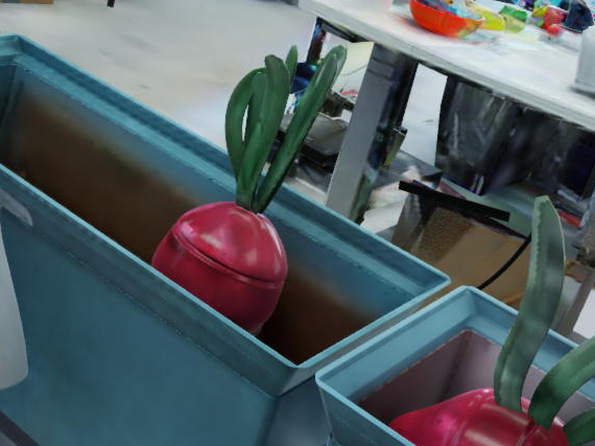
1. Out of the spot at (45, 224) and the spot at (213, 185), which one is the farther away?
the spot at (213, 185)
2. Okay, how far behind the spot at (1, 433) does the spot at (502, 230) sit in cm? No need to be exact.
about 152 centimeters
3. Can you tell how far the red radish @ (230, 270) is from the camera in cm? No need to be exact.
about 33 centimeters
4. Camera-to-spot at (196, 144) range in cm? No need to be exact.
about 41 centimeters
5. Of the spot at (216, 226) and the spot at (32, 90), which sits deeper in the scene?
the spot at (32, 90)
